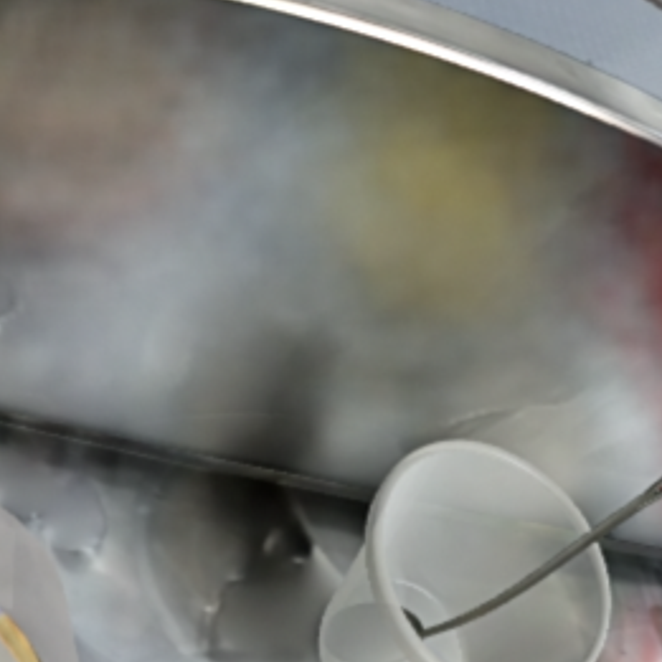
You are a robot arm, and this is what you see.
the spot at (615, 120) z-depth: 0.174 metres
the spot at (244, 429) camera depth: 0.342 metres
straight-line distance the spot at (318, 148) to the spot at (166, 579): 0.241 metres
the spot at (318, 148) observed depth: 0.189 metres
